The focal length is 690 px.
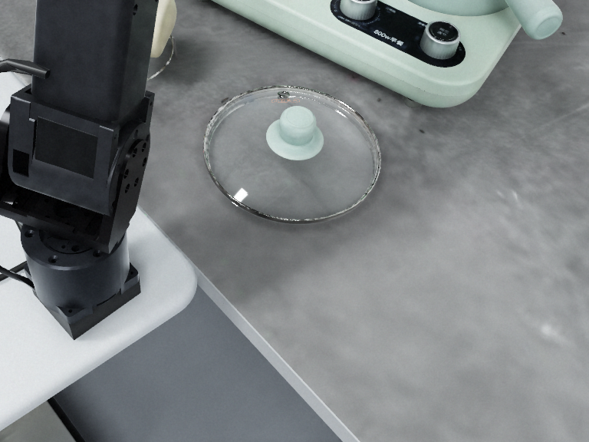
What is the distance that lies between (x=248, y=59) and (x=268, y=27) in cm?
3.6

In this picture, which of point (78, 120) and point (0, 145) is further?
point (0, 145)

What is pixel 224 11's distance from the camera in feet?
2.357

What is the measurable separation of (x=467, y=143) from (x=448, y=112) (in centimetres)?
4.1

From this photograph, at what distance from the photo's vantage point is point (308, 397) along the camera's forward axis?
0.499 meters

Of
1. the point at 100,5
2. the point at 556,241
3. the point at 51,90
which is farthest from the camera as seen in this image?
the point at 556,241

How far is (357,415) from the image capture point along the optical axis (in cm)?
48.3

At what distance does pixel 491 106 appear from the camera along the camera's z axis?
0.684 metres

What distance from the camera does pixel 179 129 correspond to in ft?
2.026

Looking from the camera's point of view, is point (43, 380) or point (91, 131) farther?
point (43, 380)

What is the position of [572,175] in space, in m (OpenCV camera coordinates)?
(0.257, -0.042, 0.642)

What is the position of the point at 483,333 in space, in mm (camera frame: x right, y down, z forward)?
(145, 86, 533)

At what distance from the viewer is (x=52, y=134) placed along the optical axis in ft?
1.272

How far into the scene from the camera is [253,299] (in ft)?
1.728

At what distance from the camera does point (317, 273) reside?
54.7cm

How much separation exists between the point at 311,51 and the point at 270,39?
4.4cm

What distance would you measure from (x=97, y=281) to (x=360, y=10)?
352 mm

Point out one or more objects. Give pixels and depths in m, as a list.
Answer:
- glass pot lid [258,159]: 0.579 m
